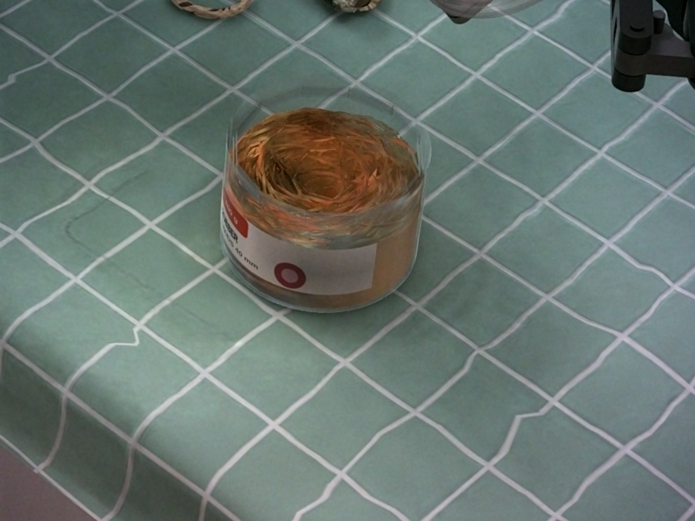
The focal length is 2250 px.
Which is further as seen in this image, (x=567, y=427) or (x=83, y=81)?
(x=83, y=81)

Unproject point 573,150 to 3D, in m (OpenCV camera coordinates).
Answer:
(0.107, -0.052, 1.059)

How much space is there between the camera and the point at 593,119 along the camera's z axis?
1075 millimetres

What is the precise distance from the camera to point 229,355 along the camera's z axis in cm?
94.9

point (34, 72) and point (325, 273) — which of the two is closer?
point (325, 273)

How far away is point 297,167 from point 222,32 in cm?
14.3

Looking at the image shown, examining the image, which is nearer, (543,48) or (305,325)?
(305,325)

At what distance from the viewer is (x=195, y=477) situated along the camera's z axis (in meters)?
0.91

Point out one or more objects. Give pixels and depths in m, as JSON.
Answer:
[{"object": "clear round plastic container", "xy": [323, 208], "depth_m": 0.954}, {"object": "beige twine", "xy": [186, 7], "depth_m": 1.101}]

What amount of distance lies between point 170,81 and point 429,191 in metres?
0.14

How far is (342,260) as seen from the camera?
0.95 m

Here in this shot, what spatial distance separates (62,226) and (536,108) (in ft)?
0.78

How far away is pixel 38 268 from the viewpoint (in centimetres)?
97.5

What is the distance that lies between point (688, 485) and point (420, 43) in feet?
0.94

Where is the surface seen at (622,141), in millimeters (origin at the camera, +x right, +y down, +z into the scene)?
(131, -56, 1066)

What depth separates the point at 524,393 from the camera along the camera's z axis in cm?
94.9

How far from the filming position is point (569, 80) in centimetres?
109.3

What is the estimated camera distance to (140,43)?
108.6cm
